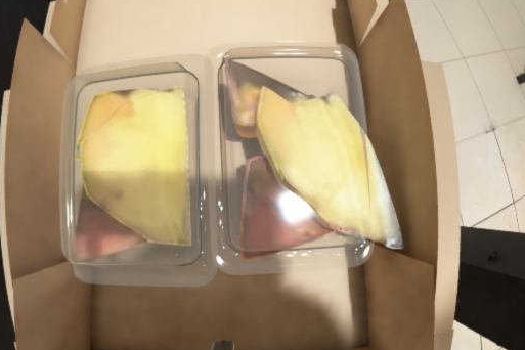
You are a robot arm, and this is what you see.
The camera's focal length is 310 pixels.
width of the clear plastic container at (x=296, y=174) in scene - 8.8 cm
